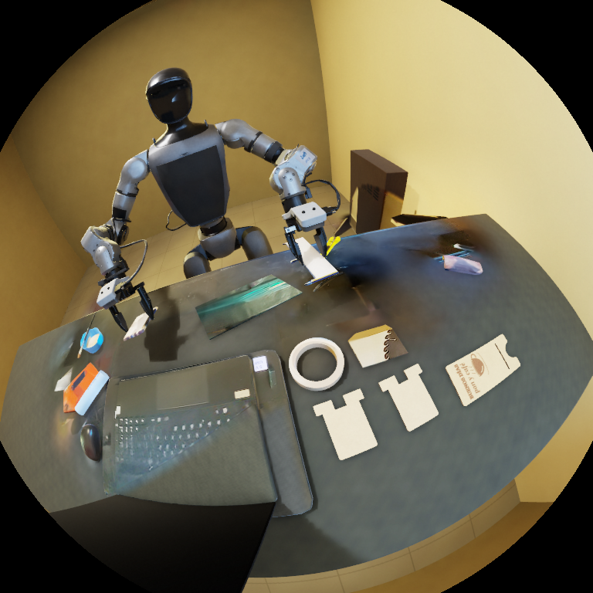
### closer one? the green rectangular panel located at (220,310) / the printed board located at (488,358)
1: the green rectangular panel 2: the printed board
2

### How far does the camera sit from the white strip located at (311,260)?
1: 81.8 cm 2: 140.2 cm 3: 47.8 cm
3

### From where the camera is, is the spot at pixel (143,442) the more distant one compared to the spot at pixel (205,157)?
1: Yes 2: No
2

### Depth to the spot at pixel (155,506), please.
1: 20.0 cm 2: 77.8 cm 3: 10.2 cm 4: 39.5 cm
1

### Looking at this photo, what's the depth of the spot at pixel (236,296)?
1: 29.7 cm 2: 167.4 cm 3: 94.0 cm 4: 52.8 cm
4

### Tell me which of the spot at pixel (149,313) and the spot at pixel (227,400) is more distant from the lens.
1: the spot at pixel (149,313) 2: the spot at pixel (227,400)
1

